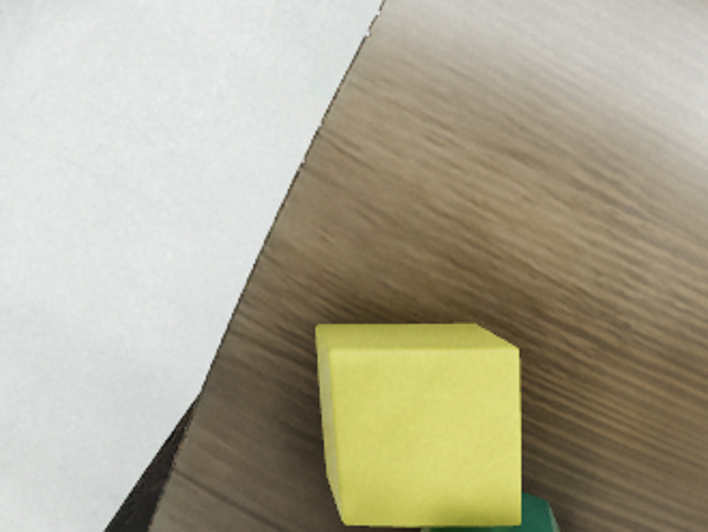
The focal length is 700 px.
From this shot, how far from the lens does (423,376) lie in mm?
141

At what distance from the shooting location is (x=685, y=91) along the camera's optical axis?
149 mm

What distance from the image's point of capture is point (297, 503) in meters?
0.179

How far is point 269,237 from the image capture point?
6.77 inches

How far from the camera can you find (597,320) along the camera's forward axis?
159 mm

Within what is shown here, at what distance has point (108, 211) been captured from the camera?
95.0 centimetres

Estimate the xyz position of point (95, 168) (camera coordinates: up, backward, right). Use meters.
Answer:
(0.131, -0.947, -0.370)

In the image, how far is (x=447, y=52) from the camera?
0.521ft

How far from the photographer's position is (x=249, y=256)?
91.6 centimetres

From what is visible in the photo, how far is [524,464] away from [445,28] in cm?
10.8

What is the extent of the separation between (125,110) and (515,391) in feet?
2.948

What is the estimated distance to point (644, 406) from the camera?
159 mm

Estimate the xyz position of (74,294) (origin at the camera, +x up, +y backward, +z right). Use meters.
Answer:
(-0.046, -0.976, -0.412)

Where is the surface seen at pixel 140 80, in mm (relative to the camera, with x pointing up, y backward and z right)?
(248, -920, -302)
